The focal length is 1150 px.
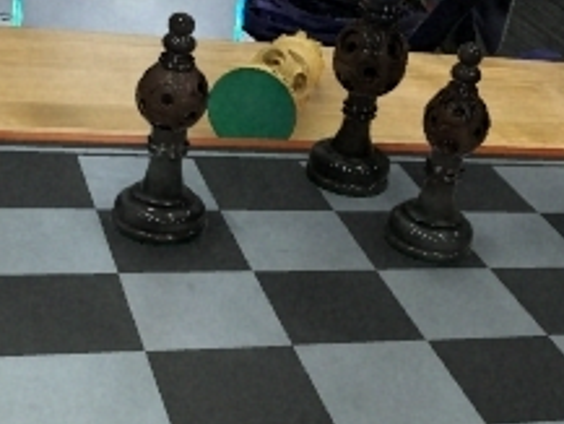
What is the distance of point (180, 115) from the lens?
330 mm

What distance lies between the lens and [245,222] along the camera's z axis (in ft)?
1.209

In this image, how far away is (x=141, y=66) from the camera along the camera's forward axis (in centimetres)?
54.3

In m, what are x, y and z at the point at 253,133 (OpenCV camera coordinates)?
(-0.011, -0.031, 0.462)

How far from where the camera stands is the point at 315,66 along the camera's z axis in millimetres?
525

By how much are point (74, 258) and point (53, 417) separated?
7.4 cm

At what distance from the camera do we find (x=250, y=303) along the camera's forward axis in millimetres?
324

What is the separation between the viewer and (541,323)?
33.8 centimetres

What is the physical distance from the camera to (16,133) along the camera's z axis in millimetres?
405

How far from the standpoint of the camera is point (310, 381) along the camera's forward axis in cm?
29.4

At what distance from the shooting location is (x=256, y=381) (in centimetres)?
29.0

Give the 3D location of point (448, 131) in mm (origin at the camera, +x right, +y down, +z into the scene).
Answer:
(50, -24, 346)

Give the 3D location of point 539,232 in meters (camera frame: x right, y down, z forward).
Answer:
(0.090, 0.007, 0.396)
